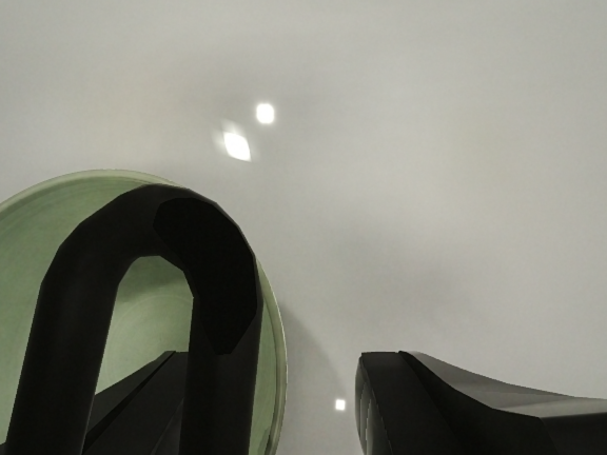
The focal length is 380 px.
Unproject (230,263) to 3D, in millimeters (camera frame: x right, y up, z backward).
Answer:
(-4, -2, -20)

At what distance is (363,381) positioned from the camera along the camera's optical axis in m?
0.08

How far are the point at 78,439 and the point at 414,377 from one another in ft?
0.24

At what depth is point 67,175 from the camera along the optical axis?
0.13 metres

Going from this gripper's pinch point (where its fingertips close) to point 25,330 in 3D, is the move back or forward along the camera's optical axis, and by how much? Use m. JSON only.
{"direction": "forward", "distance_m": 0.065}

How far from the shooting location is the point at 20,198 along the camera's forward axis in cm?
13.3

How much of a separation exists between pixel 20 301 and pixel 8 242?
1.12 inches

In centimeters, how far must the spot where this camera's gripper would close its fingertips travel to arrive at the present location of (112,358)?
11.0

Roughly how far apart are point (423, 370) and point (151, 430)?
0.05 metres

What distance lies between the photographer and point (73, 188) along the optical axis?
5.41 inches

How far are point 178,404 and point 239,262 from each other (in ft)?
0.20

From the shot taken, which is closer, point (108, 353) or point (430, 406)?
point (430, 406)

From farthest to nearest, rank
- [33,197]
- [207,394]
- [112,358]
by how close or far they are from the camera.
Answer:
1. [112,358]
2. [33,197]
3. [207,394]

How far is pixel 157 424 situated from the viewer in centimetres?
6.3

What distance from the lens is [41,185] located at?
133mm

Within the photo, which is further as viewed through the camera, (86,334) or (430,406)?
(430,406)

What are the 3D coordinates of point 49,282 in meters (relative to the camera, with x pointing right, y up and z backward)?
(-0.012, -0.003, -0.018)

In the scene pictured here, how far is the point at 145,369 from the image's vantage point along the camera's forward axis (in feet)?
0.27

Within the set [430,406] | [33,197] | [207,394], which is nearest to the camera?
[207,394]

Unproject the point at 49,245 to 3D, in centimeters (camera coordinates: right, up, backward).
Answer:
(-10.3, -0.8, -15.7)

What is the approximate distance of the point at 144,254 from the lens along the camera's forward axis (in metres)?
0.02

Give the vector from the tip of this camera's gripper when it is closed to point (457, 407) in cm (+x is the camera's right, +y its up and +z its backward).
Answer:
(2.7, 1.3, 3.9)

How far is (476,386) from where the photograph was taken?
0.194ft

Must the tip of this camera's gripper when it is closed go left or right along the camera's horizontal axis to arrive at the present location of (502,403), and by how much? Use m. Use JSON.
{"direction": "right", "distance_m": 0.029}

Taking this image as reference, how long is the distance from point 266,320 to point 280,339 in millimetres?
42

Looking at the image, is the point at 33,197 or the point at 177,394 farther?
the point at 33,197

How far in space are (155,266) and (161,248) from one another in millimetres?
167
